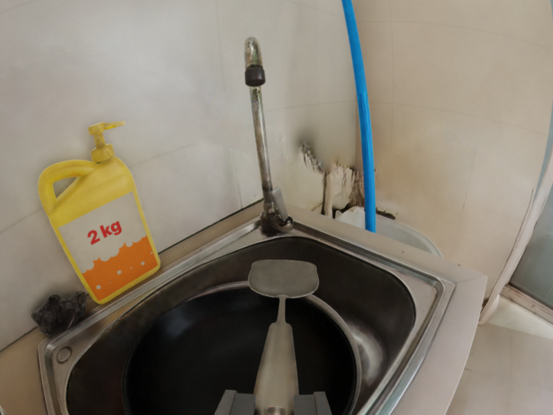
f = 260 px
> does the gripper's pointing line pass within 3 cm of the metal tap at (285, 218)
No
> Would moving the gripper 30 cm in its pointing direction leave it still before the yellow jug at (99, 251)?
No
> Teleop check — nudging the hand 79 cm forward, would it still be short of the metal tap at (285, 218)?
No
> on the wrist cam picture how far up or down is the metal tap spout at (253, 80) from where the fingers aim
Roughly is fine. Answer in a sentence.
Go 21 cm up.
